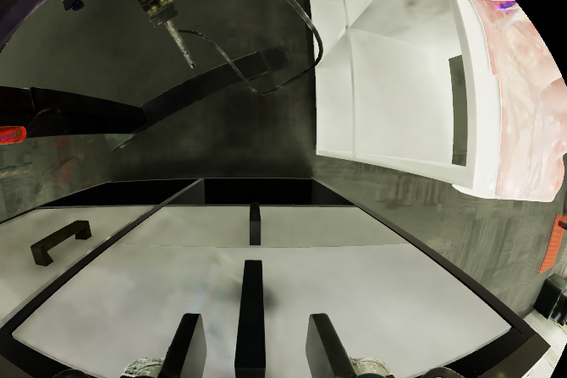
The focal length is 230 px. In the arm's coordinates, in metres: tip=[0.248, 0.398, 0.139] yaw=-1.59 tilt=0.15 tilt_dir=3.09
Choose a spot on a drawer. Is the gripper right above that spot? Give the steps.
Drawer: at (338, 232)
Where the gripper would land: (255, 221)
Error right in the image ≈ 0.100 m
Error up in the image ≈ -0.026 m
Image right, in the arm's axes = (cos(yaw), sin(yaw)) = (cos(-1.59), sin(-1.59)) = (-0.019, -1.000)
Image up, in the arm's axes = (-sin(yaw), cos(yaw)) = (1.000, -0.019)
Move = error right × image right + error up × image up = 0.100 × (-0.019, -1.000) + (-0.026) × (1.000, -0.019) = (-0.028, -0.100) m
Target = tip + move = (0.248, 0.398) + (-0.028, -0.100) = (0.220, 0.298) m
Length of the move = √((-0.028)² + (-0.100)²) = 0.104 m
Lined up (within 0.02 m)? 0.104 ≥ 0.02, so no
